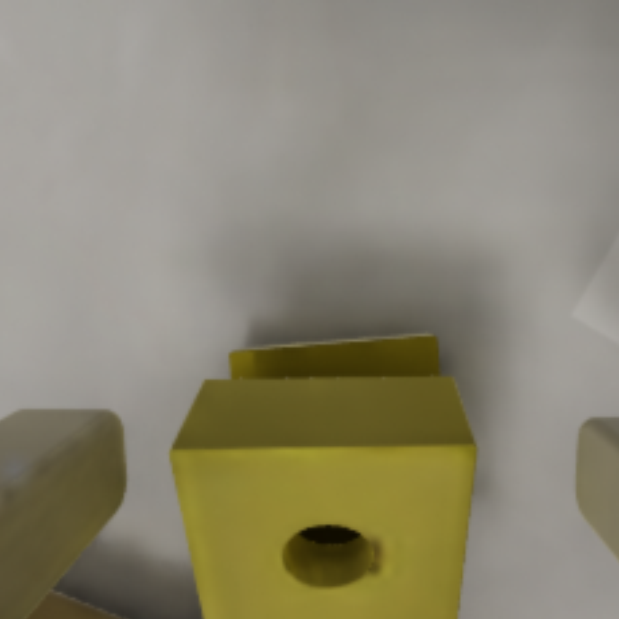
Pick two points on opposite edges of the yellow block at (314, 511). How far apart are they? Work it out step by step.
Physical size ≈ 4.9 cm
Edges: (183, 514), (470, 509)
Size in pixels = √((470 - 183)² + (514 - 509)²) = 287 px
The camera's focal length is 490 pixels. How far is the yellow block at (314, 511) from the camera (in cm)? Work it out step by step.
Distance = focal length × physical size / size in pixels = 490 × 4.9 / 287 = 8.4 cm
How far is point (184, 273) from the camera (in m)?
0.13
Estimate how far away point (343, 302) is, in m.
0.13
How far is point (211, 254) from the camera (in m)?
0.13
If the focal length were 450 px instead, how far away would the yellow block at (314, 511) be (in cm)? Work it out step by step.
Distance = focal length × physical size / size in pixels = 450 × 4.9 / 287 = 7.7 cm
